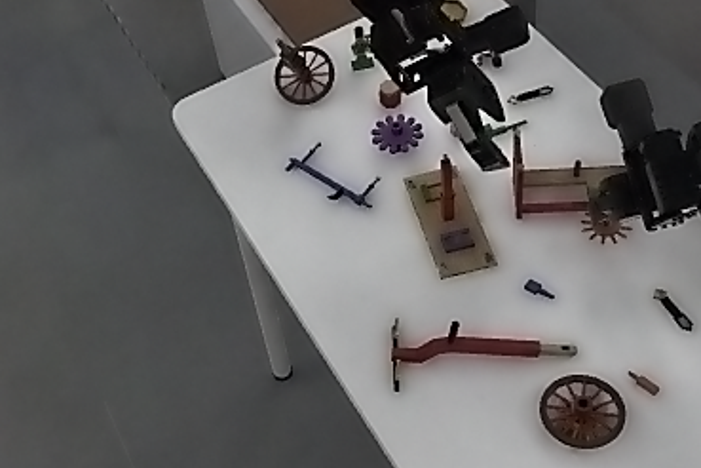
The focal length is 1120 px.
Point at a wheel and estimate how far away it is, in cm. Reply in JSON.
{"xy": [582, 421], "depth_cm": 136.7}
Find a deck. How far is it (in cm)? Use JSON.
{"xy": [458, 234], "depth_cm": 159.8}
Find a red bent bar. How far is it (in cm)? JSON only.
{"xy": [418, 352], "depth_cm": 147.9}
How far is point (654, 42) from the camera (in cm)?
286.1
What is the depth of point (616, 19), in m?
2.94
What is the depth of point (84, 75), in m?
3.22
